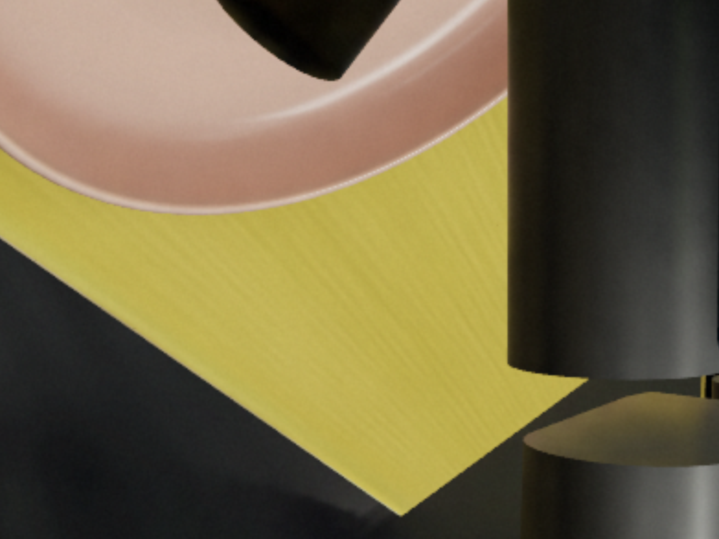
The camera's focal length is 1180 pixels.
Tell me the distance between the camera and point (x=635, y=133).
(A) 6.8 centimeters (B) 4.6 centimeters
(A)
Please report how much more distance separates the camera from point (x=306, y=363) than from point (x=528, y=46).
(A) 164.6 centimeters (B) 81.8 centimeters (C) 40.6 centimeters
(C)
Estimate the camera's range to point (x=445, y=46).
(A) 23.1 centimeters (B) 15.0 centimeters (C) 35.4 centimeters
(C)
What distance separates point (x=532, y=63) from the camera?
(A) 14.5 centimeters (B) 5.0 centimeters (C) 7.1 centimeters (D) 10.1 centimeters
(C)
